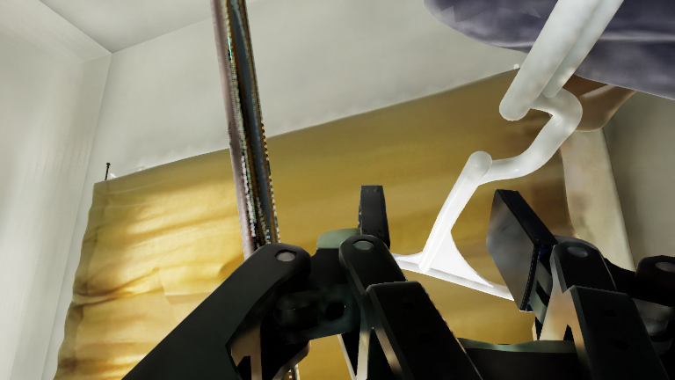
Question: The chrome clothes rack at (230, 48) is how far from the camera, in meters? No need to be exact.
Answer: 0.3 m

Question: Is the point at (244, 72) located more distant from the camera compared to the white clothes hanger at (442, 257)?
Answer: Yes

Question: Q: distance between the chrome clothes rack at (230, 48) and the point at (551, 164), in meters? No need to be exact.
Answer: 1.1 m

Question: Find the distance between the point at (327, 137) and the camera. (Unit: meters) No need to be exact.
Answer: 1.5 m

